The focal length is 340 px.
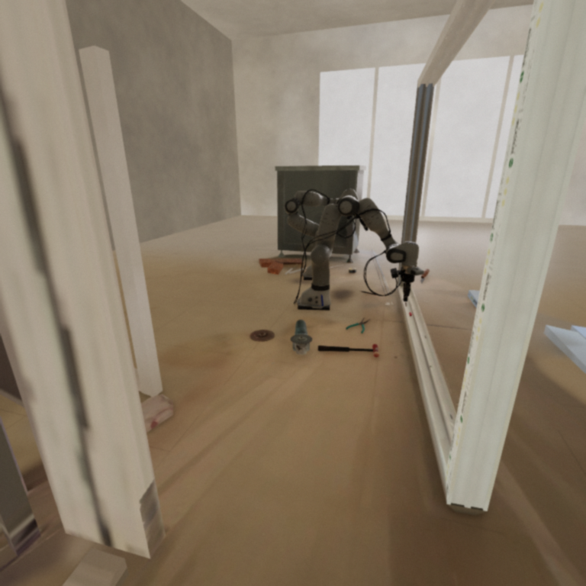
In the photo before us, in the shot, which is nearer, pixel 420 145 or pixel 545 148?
pixel 545 148

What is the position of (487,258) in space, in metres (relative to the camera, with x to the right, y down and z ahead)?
(0.400, -0.071, 0.698)

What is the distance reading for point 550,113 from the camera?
568mm

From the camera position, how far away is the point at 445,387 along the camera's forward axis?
1281mm

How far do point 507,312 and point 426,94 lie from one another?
1.899m

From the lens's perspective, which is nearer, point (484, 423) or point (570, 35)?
point (570, 35)

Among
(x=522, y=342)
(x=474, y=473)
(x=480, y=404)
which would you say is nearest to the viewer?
(x=522, y=342)

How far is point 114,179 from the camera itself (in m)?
1.052

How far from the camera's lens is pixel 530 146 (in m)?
0.590

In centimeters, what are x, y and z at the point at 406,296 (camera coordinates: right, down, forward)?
(67.4, 2.0, 201.8)

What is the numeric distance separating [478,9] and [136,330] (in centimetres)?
162.6

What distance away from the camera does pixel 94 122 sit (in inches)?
39.94

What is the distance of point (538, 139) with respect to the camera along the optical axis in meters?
0.584

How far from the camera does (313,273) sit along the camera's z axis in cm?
211.4

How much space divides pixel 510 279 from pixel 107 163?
1131 millimetres

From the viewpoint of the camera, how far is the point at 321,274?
82.23 inches

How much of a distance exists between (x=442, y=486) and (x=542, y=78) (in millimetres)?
941
